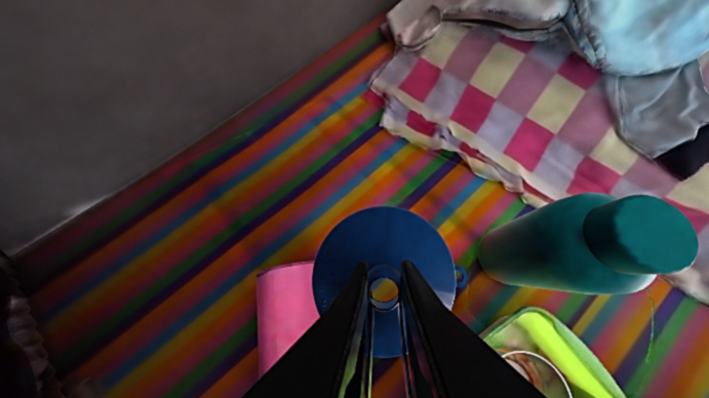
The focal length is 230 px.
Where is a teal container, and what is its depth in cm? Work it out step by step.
Pixel: (541, 261)
Edge pixels: (567, 197), (567, 292)
Span in pixels = 292 - 197 = 95 px
Physical span ≈ 9.4 cm
Depth = focal length * physical span / span in pixels = 230 * 9.4 / 95 = 22.8 cm
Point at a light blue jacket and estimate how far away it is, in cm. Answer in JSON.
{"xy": [637, 5], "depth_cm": 33.5}
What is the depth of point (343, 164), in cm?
47.0
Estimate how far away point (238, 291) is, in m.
0.40
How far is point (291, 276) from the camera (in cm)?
31.4
